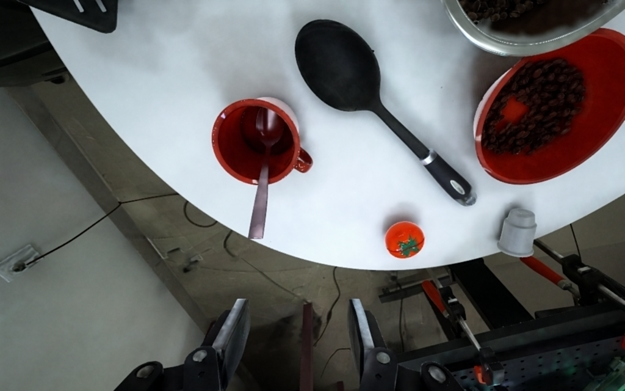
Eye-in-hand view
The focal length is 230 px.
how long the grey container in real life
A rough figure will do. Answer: 8 cm
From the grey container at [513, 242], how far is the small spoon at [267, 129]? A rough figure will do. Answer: 41 cm
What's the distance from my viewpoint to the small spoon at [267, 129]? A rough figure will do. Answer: 30 cm
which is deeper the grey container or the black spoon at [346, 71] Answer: The grey container
